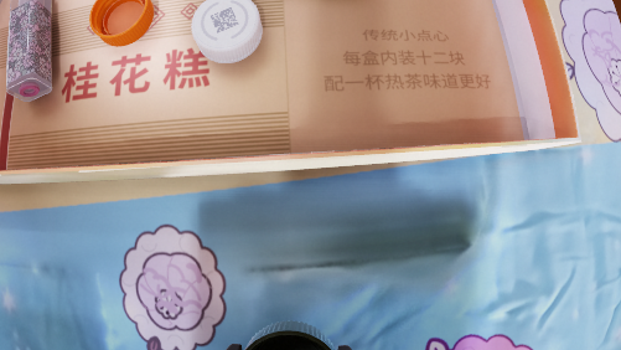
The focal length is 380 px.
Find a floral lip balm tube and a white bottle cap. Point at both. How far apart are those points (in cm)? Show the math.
Floral lip balm tube: at (22, 39), depth ≈ 14.1 cm
White bottle cap: at (226, 22), depth ≈ 14.8 cm
Offset in the image plane ≈ 10.3 cm
Depth offset = 14.8 - 14.1 = 0.7 cm
Straight-line distance = sqrt(offset in the image plane^2 + depth offset^2) = sqrt(10.3^2 + 0.7^2) = 10.3 cm
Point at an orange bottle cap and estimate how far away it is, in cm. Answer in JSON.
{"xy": [113, 15], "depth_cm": 16.2}
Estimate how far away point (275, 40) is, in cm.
16.0
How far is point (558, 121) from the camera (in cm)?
13.2
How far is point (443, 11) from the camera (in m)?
0.164
